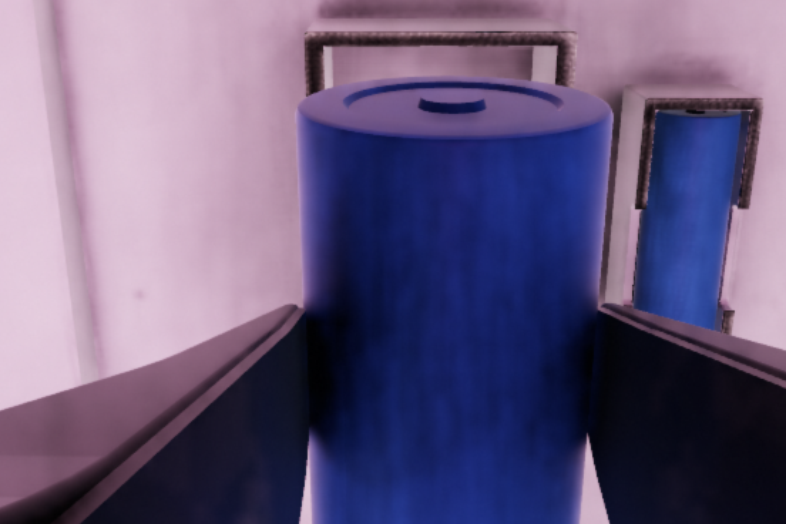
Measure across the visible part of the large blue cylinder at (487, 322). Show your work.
Real size ≈ 3.0 cm
Edges: (306, 322), (596, 322)
Size in the image = 596 - 306 = 290 px
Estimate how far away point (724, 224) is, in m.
0.143
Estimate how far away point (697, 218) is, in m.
0.141
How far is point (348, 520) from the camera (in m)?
0.093
